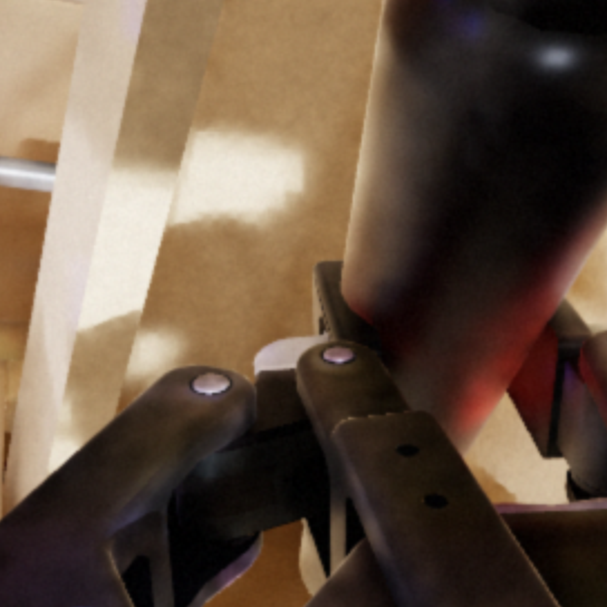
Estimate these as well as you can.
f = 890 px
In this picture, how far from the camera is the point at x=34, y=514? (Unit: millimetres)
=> 93 mm.
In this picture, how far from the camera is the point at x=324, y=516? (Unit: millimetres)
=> 129 mm.
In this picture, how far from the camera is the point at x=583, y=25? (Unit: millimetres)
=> 83 mm.
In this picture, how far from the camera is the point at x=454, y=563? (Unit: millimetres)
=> 80 mm.
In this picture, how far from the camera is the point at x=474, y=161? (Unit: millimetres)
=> 95 mm.
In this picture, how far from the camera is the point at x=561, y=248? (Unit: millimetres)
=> 109 mm.
